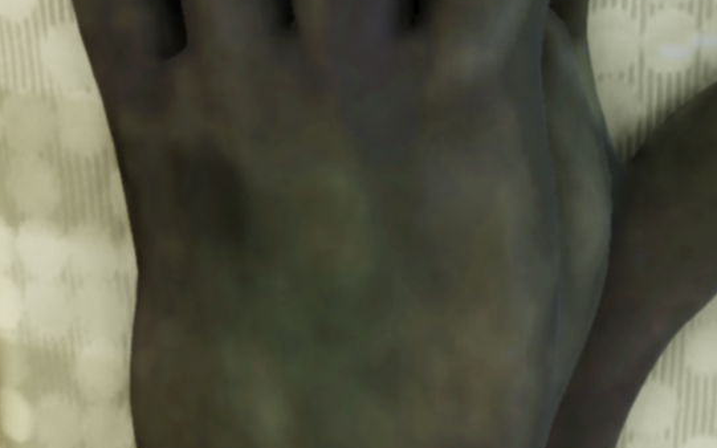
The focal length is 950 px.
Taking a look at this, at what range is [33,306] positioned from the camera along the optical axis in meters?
0.24

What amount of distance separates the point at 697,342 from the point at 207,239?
12.9 centimetres

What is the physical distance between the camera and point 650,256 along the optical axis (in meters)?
0.21

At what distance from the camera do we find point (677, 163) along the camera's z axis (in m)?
0.21

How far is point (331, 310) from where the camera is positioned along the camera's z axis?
0.17 metres

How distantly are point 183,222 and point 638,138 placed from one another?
4.33 inches

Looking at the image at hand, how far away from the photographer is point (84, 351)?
23.7cm

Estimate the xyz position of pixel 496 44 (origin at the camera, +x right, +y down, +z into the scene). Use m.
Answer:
(0.023, -0.030, 0.161)

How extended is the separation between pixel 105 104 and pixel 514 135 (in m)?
0.08

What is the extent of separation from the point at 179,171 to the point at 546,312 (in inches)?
2.86

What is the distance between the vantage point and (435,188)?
163 millimetres

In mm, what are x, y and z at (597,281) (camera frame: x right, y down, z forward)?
(47, 11, 186)

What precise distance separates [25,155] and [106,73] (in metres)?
0.06

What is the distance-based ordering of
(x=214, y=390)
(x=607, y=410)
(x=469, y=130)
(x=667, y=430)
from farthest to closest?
(x=667, y=430) > (x=607, y=410) > (x=214, y=390) > (x=469, y=130)

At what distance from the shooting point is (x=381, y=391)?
17.0cm

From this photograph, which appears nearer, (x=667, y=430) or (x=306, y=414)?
(x=306, y=414)

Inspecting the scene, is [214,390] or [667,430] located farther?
[667,430]

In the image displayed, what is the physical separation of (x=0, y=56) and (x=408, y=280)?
118mm

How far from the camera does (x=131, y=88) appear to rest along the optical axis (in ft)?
0.59

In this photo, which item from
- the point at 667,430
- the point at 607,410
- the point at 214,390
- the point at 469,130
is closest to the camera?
the point at 469,130

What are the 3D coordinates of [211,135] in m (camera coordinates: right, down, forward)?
(-0.027, -0.016, 0.174)

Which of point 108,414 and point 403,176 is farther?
point 108,414

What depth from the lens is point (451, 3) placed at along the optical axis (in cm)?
16.0
